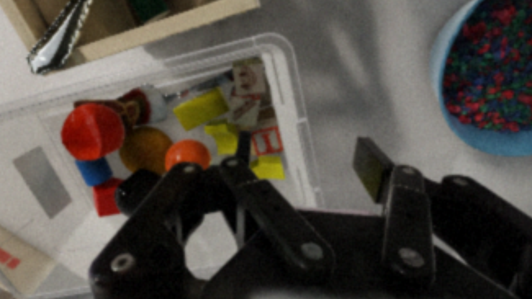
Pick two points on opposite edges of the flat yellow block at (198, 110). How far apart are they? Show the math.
Physical span ≈ 6.1 cm
Edges: (178, 120), (225, 97)
Apparent span = sqrt((225 - 178)^2 + (120 - 97)^2) = 52 px
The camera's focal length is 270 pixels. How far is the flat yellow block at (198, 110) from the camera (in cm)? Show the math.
Distance = focal length * physical span / apparent span = 270 * 6.1 / 52 = 31.7 cm
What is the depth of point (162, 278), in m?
0.068
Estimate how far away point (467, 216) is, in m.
0.115
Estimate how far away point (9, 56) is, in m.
0.304
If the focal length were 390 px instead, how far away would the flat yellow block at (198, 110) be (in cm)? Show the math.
Distance = focal length * physical span / apparent span = 390 * 6.1 / 52 = 45.8 cm
